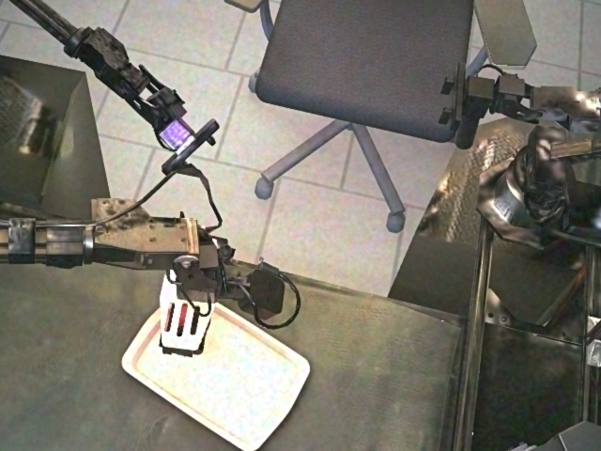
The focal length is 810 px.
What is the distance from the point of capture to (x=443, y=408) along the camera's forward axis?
110.9 centimetres

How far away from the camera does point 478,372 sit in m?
1.12

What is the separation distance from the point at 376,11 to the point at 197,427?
1.19 meters

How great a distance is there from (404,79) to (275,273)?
95.9 cm

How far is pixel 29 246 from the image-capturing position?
0.82 meters

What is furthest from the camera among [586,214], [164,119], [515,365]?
[586,214]

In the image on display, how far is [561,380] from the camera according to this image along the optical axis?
1147 mm

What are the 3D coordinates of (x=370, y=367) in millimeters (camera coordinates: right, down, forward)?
(97, 197, 1129)

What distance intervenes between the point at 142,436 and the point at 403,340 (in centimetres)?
38.0

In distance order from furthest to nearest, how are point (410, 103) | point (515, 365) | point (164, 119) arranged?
point (410, 103) > point (515, 365) > point (164, 119)

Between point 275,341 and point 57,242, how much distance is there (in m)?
0.39

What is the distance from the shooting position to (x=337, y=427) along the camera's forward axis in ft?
3.55

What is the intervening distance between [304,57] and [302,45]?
0.04 m

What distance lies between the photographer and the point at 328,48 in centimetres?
184.6

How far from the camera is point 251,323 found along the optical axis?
1133 millimetres

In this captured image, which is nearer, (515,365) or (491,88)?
(491,88)

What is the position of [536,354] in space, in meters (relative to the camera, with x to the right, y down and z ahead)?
(0.339, 0.185, 1.164)

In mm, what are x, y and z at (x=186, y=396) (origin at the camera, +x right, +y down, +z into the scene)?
(-151, 227, 1082)

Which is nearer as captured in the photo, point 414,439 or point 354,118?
point 414,439

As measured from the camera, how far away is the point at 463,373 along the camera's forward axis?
1.13 m

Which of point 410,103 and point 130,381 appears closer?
point 130,381

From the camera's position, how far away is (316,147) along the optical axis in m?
2.13

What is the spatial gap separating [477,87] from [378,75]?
0.79 metres
